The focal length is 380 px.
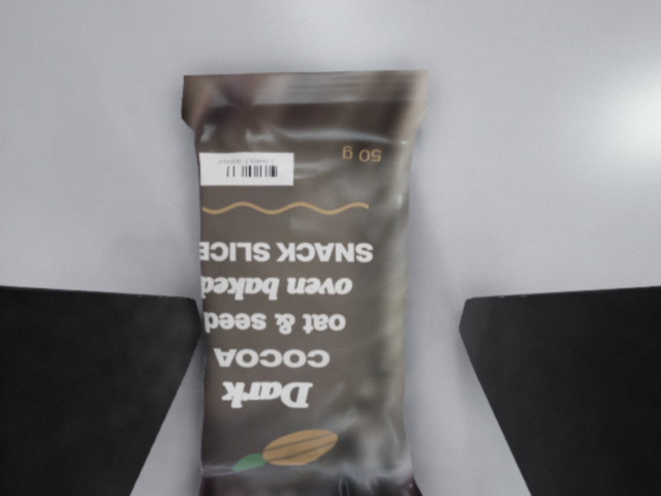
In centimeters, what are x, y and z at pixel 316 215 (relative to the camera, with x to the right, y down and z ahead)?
(-0.4, -0.9, 10.1)

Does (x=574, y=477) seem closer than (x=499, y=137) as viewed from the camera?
Yes

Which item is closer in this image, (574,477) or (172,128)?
(574,477)

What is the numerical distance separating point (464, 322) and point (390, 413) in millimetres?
32

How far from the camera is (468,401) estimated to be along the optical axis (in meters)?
0.12

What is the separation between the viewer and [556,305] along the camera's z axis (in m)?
0.06

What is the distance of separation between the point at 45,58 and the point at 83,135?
2.3cm

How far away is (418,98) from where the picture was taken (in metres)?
0.10

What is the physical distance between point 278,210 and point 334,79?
1.50 inches

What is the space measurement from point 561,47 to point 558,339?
88 millimetres

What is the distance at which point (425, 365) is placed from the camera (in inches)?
4.59

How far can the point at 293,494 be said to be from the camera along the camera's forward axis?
11.1cm

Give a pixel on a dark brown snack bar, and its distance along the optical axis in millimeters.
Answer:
(314, 188), 100 millimeters

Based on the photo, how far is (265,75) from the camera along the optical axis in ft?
0.34

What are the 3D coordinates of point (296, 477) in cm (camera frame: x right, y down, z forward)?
(-1.0, 6.5, 10.9)

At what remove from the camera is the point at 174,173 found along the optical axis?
0.11 m

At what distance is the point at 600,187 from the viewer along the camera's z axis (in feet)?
0.36
